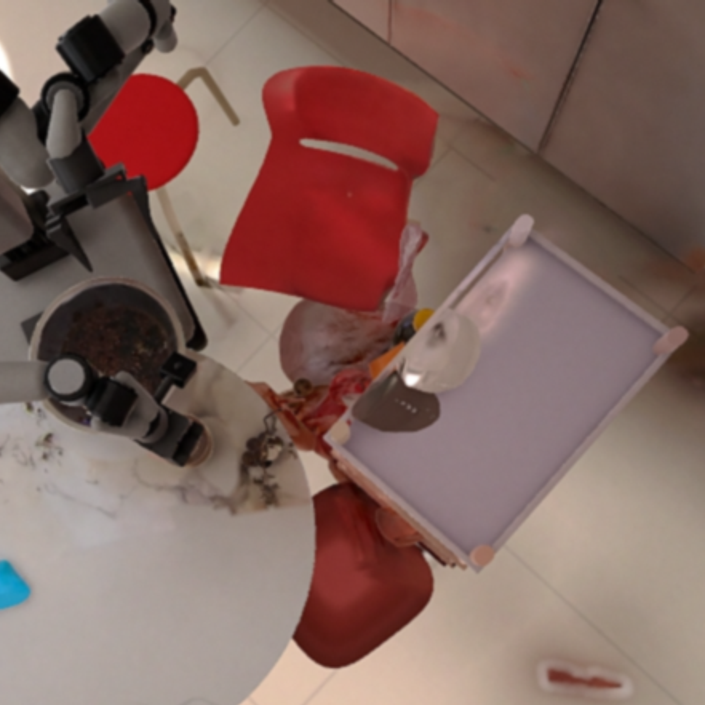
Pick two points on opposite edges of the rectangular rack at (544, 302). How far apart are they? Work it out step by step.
Real size ≈ 43.3 cm
Endpoints: (396, 511), (600, 278)
Size in pixels = sqrt((600 - 396)^2 + (511 - 278)^2) = 310 px
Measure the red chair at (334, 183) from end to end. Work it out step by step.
Real size ≈ 43.5 cm
Endpoints: (306, 300), (361, 72)
Size in pixels = sqrt((361 - 306)^2 + (300 - 72)^2) = 235 px
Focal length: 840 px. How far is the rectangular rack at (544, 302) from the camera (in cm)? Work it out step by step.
Depth = focal length * real size / size in pixels = 840 * 43.3 / 310 = 117.3 cm
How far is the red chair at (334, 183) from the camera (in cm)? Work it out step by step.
Depth = focal length * real size / size in pixels = 840 * 43.5 / 235 = 155.5 cm
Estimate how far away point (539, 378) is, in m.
1.158
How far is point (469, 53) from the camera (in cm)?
165.5
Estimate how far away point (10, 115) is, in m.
1.126
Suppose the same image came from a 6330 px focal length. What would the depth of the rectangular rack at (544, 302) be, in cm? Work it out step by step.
Depth = focal length * real size / size in pixels = 6330 * 43.3 / 310 = 884.2 cm
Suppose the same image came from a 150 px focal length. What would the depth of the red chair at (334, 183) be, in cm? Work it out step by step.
Depth = focal length * real size / size in pixels = 150 * 43.5 / 235 = 27.8 cm
